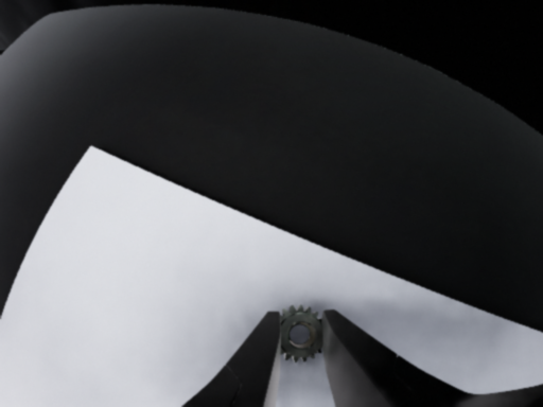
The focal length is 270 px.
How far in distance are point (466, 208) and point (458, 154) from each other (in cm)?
3.9

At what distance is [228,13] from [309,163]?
7.40 inches

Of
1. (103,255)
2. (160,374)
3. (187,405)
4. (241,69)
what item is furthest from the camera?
(241,69)

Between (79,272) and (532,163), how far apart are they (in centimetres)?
31.7

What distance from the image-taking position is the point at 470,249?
0.122 metres

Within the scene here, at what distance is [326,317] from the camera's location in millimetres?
81

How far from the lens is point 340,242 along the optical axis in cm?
12.6

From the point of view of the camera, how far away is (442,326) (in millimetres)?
102

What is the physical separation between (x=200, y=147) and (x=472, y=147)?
0.582 feet

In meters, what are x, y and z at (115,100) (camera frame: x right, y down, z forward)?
(-0.115, -0.076, 0.169)

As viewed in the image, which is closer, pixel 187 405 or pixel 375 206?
pixel 187 405

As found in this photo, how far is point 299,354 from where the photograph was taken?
0.081 metres

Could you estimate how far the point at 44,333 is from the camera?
0.099 meters

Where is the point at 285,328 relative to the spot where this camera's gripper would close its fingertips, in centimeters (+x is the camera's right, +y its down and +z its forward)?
(-0.4, 0.0, -0.4)

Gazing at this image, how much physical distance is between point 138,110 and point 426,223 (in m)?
0.190

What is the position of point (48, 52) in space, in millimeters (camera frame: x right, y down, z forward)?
(-272, -184, 218)

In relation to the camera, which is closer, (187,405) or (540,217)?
(187,405)

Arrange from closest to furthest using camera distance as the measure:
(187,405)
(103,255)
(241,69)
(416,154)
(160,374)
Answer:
(187,405) < (160,374) < (103,255) < (416,154) < (241,69)

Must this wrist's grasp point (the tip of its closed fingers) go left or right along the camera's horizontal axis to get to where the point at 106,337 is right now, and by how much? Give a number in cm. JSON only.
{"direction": "left", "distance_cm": 8.6}

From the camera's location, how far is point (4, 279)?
0.376 feet

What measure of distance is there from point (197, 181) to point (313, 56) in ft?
0.418

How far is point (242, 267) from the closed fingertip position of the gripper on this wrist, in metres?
0.037

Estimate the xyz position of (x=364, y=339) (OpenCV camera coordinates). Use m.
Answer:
(0.025, 0.036, 0.063)

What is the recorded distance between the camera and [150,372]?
96mm

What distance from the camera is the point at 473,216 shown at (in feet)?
0.426

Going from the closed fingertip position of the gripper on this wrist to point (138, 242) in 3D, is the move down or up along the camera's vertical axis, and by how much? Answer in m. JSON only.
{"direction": "up", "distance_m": 0.023}

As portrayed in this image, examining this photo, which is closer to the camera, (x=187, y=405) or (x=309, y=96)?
(x=187, y=405)
